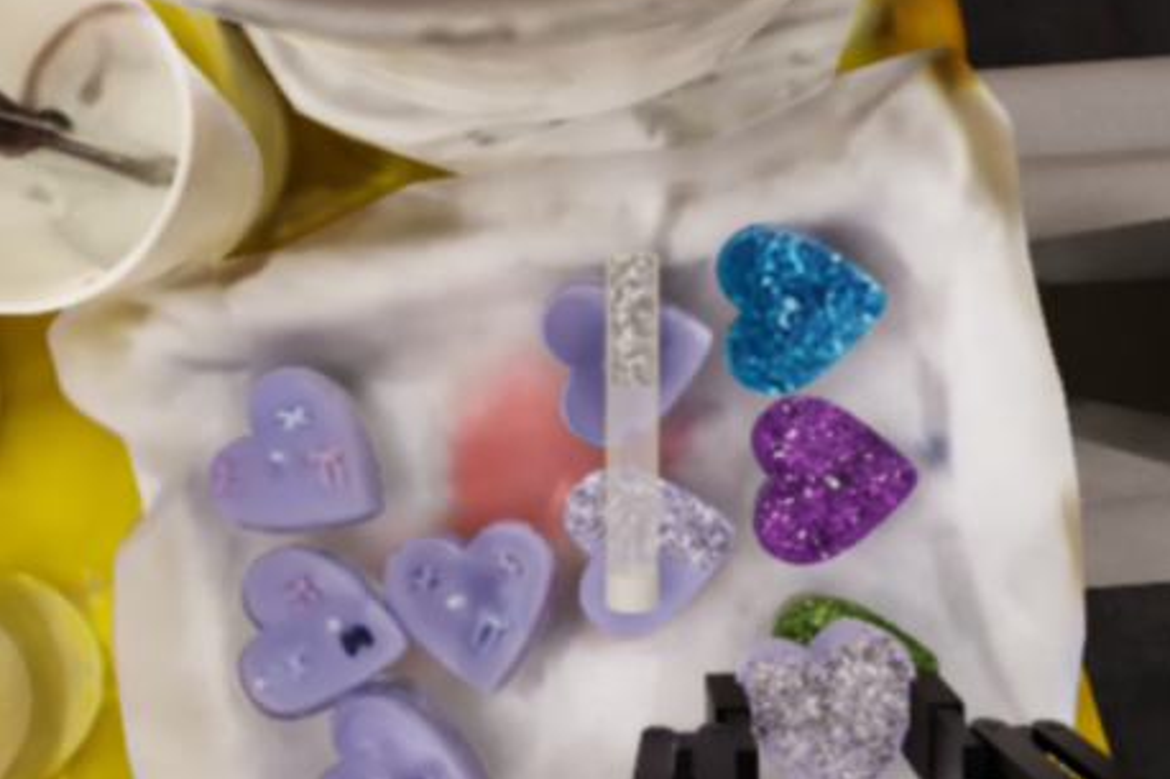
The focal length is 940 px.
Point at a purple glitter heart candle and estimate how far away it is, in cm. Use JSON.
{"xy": [823, 448], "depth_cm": 21.0}
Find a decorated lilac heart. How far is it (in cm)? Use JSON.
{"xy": [300, 432], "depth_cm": 20.9}
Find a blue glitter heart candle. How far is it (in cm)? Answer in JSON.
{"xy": [800, 302], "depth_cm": 20.9}
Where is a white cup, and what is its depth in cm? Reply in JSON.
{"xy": [121, 174], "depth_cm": 20.7}
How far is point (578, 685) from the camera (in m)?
0.22
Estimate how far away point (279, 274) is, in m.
0.20
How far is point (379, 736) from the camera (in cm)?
21.1
